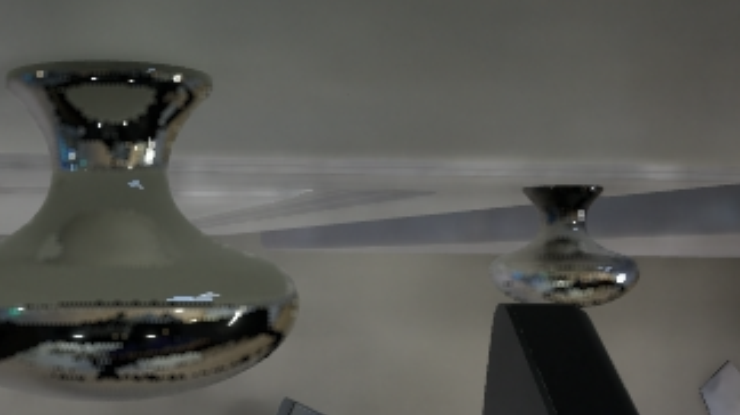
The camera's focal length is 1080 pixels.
Relative to the gripper, pixel (519, 208) is on the right.
Measured against the claw, pixel (608, 167) lies right.
The range from the camera to pixel (608, 167) is 20.2 cm.
The depth at pixel (519, 208) is 37.5 cm.
